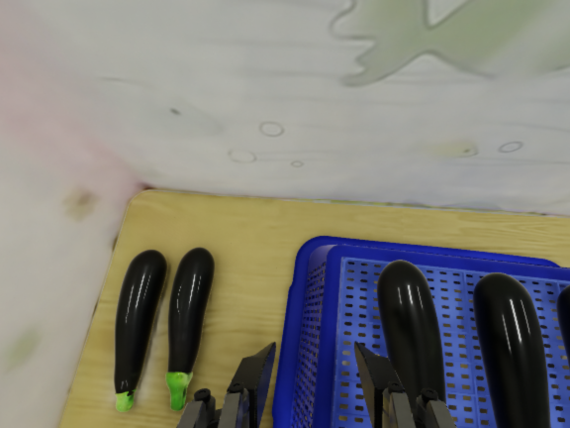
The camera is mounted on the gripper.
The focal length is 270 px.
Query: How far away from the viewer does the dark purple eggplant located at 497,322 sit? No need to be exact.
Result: 18 centimetres
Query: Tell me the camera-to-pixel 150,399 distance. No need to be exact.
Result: 31 centimetres
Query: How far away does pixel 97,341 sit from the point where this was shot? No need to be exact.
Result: 34 centimetres
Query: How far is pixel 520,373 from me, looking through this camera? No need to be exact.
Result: 17 centimetres
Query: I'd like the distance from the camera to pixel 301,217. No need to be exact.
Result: 37 centimetres
